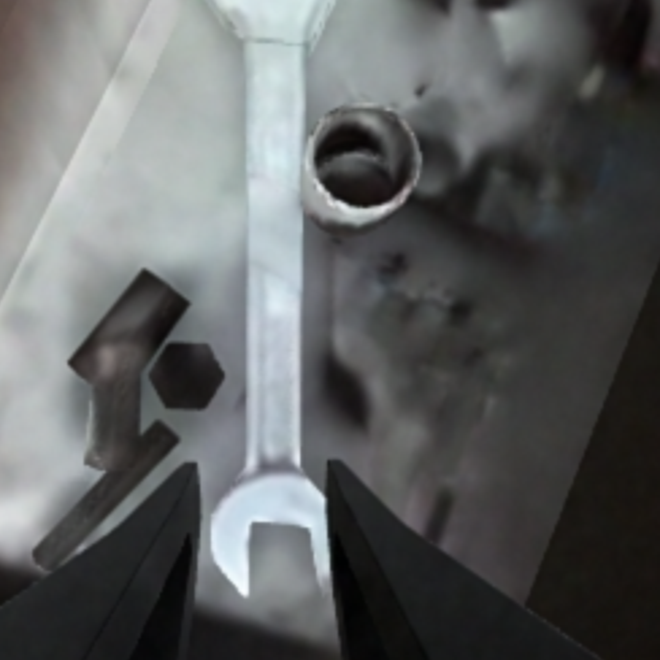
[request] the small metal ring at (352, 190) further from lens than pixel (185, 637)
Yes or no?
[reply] Yes.
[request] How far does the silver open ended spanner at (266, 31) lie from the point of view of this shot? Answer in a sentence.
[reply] In camera coordinates, the silver open ended spanner at (266, 31) has a depth of 13.2 centimetres.
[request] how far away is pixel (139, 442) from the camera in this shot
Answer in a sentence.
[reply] The camera is separated from pixel (139, 442) by 11.9 centimetres.
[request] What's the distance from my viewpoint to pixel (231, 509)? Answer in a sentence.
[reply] Pixel (231, 509) is at a depth of 12.3 centimetres.
